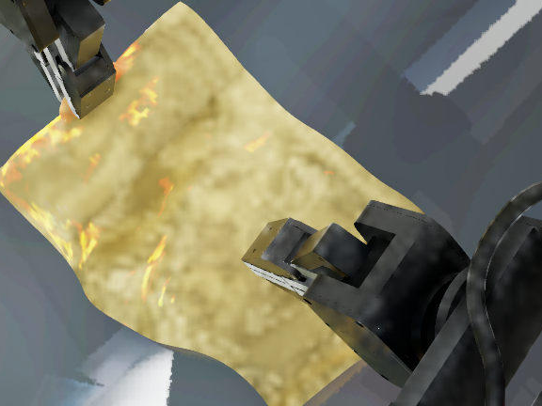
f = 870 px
(1) For my depth test, please say which of pixel (71,31) and pixel (119,195) is the farther object.
Solution: pixel (119,195)
(2) What's the range from the camera to pixel (144,210)? In cm, please.
Solution: 53.3 cm
(3) Pixel (129,227) — depth? In cm, please.
Solution: 53.1 cm
(4) Pixel (393,352) is how far from the camera? In cm, please.
Solution: 35.7 cm
(5) Let me know whether pixel (172,29) is farther from the camera than 24 cm. True or false?
Solution: true
(6) How far away does pixel (49,182) sit from the point where this was shot? In cm, please.
Solution: 53.0 cm
